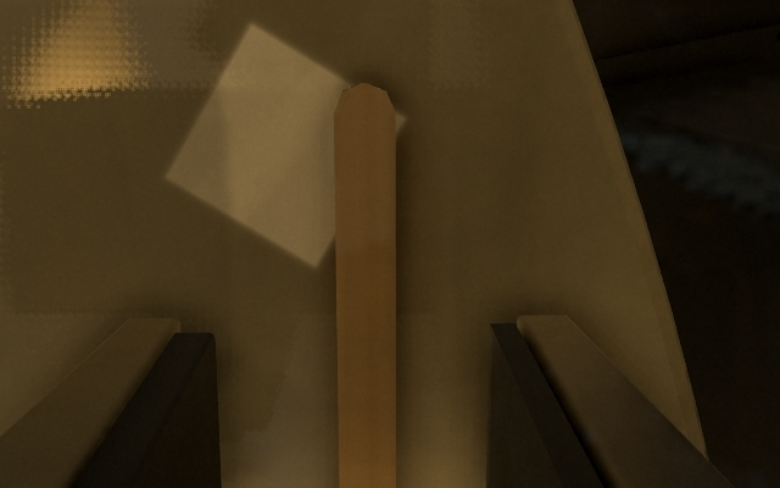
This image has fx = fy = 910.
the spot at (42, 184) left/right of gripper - Left.
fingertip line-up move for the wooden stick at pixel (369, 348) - Right by 0.2 cm, then up by 0.5 cm.
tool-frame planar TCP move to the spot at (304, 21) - Left by 0.4 cm, then up by 3.6 cm.
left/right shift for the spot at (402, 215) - Right by 0.5 cm.
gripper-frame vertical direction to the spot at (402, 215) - Up.
